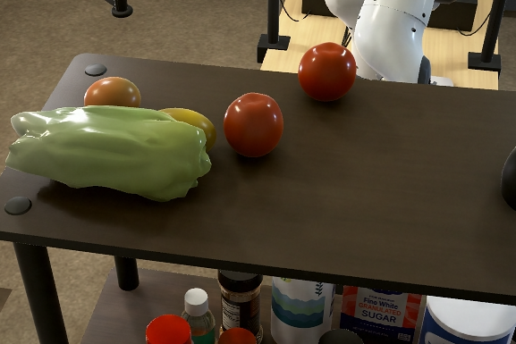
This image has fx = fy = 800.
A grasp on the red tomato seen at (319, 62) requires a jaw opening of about 60 millimetres.
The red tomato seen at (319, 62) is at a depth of 796 millimetres.
